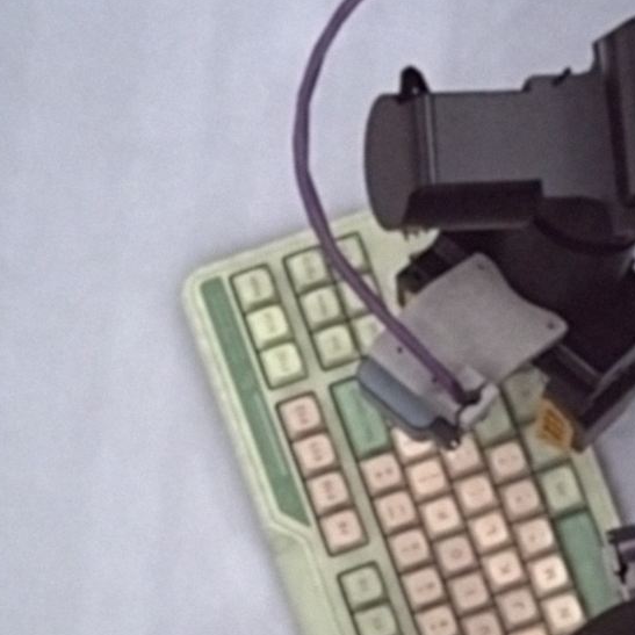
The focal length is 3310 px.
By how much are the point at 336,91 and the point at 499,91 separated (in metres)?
0.27

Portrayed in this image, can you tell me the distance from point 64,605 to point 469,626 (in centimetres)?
19.7

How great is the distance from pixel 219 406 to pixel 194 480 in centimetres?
3.7

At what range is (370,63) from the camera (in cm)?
161.0

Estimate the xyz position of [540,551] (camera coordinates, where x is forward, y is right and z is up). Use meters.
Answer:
(1.544, 0.104, -0.110)

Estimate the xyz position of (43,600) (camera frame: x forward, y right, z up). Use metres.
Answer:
(1.582, -0.131, -0.135)

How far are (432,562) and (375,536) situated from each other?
29mm

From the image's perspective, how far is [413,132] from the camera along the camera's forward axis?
1313mm

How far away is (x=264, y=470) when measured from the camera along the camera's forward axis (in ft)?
5.09

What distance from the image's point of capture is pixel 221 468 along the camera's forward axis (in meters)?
1.59

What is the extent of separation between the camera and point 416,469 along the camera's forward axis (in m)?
1.55

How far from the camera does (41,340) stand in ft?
5.25

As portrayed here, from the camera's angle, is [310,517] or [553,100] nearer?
[553,100]

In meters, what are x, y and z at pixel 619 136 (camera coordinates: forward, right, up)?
(1.295, 0.118, 0.071)

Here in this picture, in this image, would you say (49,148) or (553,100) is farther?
(49,148)

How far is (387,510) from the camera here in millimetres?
1543

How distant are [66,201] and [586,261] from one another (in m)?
0.32

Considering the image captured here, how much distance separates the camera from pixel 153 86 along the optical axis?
1.61 metres

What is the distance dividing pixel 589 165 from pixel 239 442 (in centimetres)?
29.9

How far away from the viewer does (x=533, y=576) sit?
1.54 metres
